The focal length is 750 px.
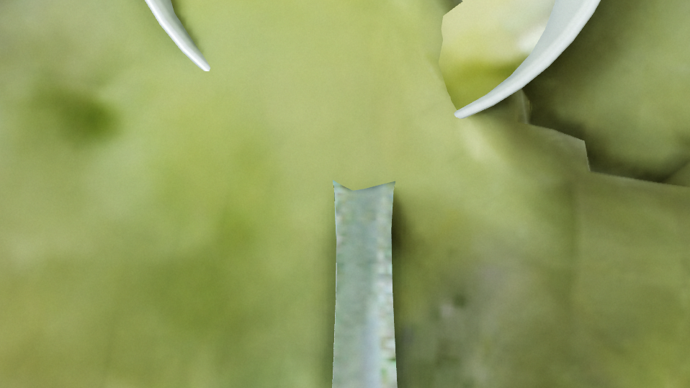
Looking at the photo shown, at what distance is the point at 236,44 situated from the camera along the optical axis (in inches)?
5.00

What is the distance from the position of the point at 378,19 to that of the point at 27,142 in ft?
0.203

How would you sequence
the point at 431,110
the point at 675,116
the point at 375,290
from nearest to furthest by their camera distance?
the point at 375,290
the point at 431,110
the point at 675,116

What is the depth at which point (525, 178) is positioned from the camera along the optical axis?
5.00 inches

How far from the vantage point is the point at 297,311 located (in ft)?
0.379

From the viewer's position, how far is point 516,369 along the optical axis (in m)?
0.115

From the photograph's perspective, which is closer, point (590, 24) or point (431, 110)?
point (431, 110)

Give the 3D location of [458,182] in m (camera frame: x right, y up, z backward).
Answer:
(0.018, 0.002, -0.123)

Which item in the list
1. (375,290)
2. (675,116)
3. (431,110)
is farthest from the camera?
(675,116)

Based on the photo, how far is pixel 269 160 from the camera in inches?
4.85

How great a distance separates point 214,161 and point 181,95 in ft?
0.045

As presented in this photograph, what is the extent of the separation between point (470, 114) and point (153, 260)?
5.8cm

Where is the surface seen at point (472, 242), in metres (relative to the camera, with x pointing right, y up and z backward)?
(0.020, -0.008, -0.120)

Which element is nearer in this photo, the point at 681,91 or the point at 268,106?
the point at 268,106

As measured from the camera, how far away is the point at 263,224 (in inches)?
4.69

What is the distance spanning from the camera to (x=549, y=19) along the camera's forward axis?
133mm

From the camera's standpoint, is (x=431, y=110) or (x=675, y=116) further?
(x=675, y=116)

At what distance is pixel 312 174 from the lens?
0.397ft

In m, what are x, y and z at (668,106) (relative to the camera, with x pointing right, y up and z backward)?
(0.066, 0.018, -0.153)

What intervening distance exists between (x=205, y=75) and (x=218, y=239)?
2.8 cm

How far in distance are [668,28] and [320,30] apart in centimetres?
7.7

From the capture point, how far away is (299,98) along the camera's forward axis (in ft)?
0.411
